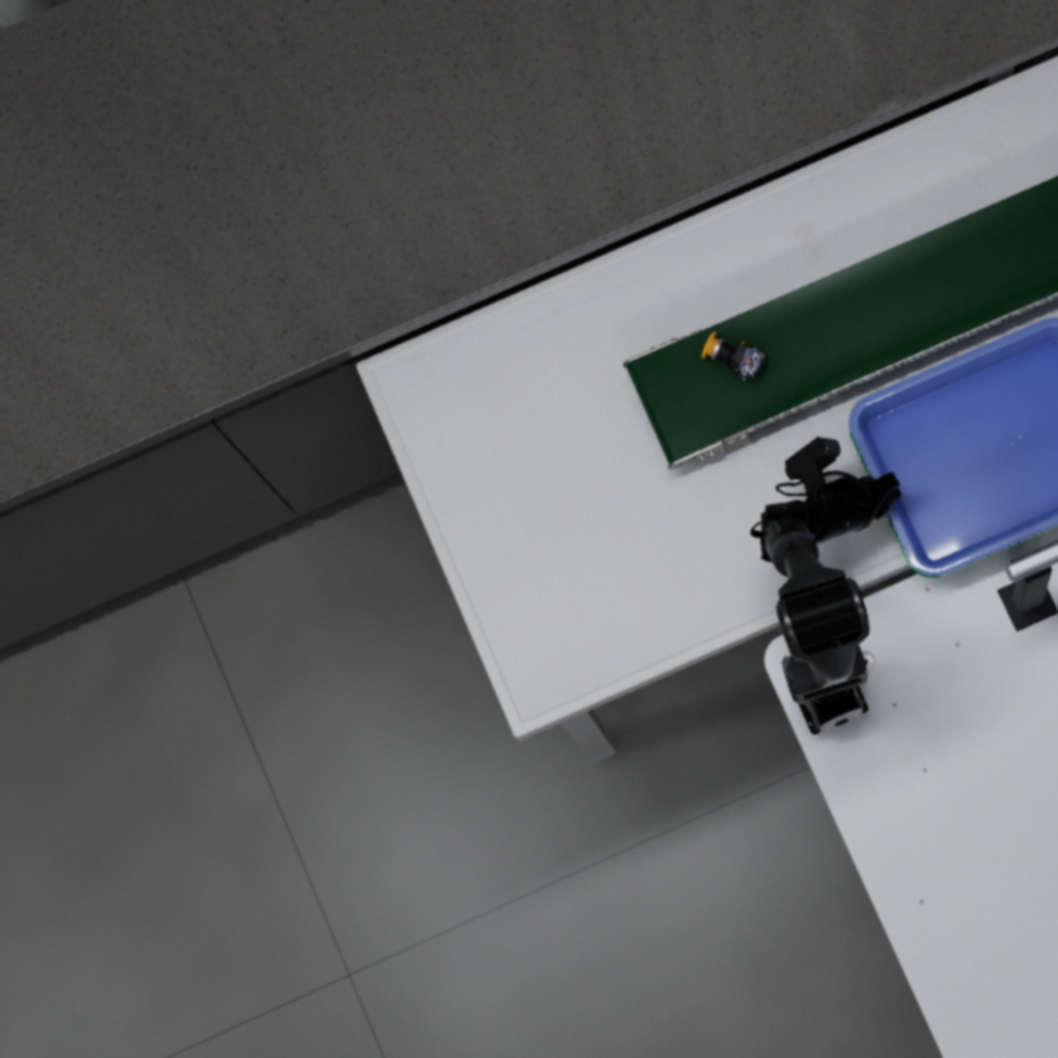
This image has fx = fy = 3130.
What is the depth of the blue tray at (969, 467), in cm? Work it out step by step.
Real size ≈ 25.2 cm
Edge pixels: (957, 356), (1034, 535)
Size in pixels = √((1034 − 957)² + (535 − 356)²) = 195 px
Depth = focal length × real size ÷ size in pixels = 3130 × 25.2 ÷ 195 = 404.5 cm
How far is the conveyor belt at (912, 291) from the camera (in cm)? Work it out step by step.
Real size ≈ 14.9 cm
Edge pixels: (893, 246), (938, 351)
Size in pixels = √((938 − 893)² + (351 − 246)²) = 114 px
Depth = focal length × real size ÷ size in pixels = 3130 × 14.9 ÷ 114 = 409.1 cm
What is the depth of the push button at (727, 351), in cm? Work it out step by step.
Real size ≈ 7.6 cm
Edge pixels: (706, 341), (760, 368)
Size in pixels = √((760 − 706)² + (368 − 341)²) = 60 px
Depth = focal length × real size ÷ size in pixels = 3130 × 7.6 ÷ 60 = 396.5 cm
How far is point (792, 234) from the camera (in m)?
4.124
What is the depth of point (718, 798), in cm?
473.4
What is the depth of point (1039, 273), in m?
4.025
